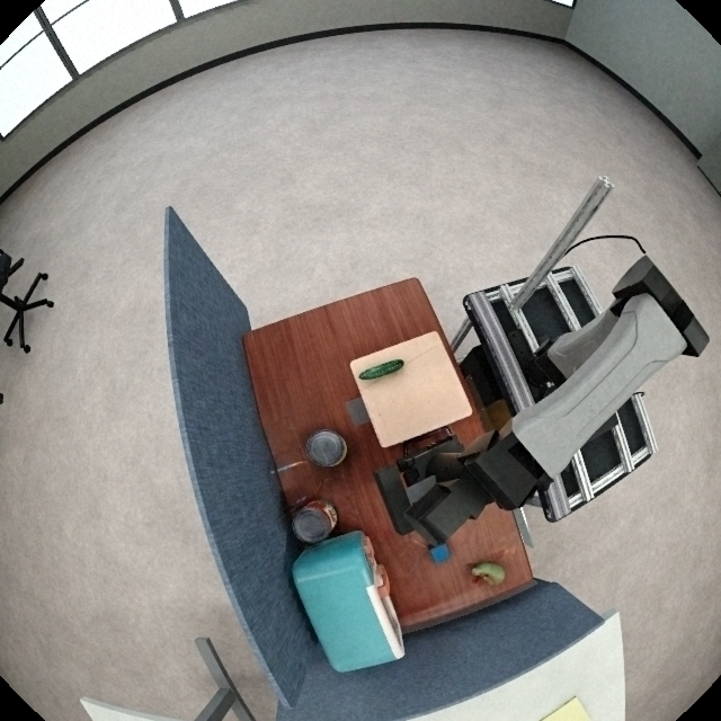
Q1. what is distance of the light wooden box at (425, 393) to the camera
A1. Approximately 512 mm.

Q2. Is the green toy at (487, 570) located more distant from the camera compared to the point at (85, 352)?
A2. No.

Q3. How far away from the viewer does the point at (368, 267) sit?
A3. Approximately 1490 mm.

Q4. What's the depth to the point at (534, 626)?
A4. Approximately 418 mm.

